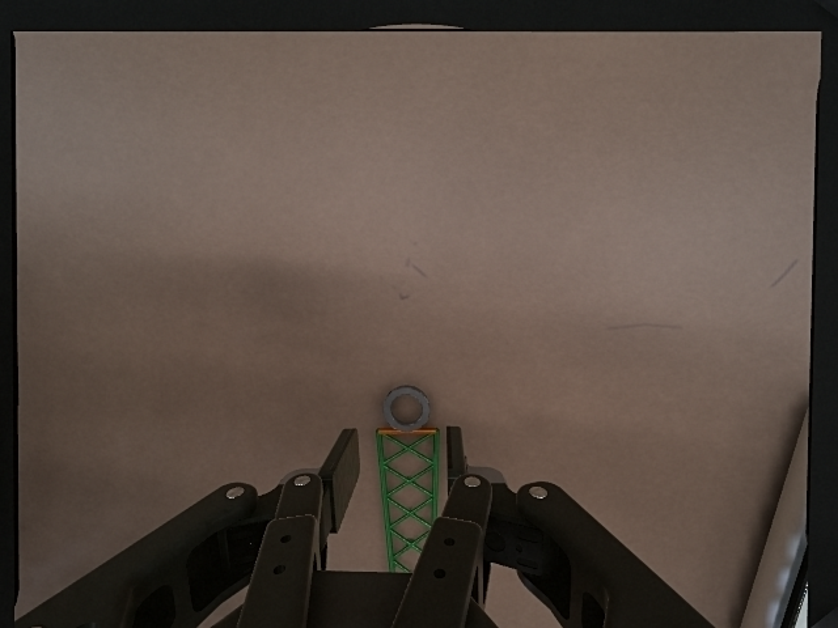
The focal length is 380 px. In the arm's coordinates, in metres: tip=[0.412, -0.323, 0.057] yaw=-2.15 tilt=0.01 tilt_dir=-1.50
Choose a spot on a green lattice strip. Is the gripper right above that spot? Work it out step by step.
Green lattice strip: at (402, 427)
Spot straight below the gripper: (412, 397)
Error right in the picture ≈ -0.005 m
Error up in the picture ≈ -0.015 m
Picture right, in the arm's axes = (cos(yaw), sin(yaw)) = (cos(-2.15), sin(-2.15)) = (-0.547, -0.837)
Picture up, in the arm's axes = (-sin(yaw), cos(yaw)) = (0.837, -0.547)
Move = error right × picture right + error up × picture up = -0.005 × (-0.547, -0.837) + (-0.015) × (0.837, -0.547) = (-0.010, 0.012) m
Target = tip + move = (0.412, -0.323) + (-0.010, 0.012) = (0.402, -0.311) m
Length of the move = √((-0.010)² + 0.012²) = 0.016 m
Lined up (within 0.02 m)? 0.016 < 0.02, so yes
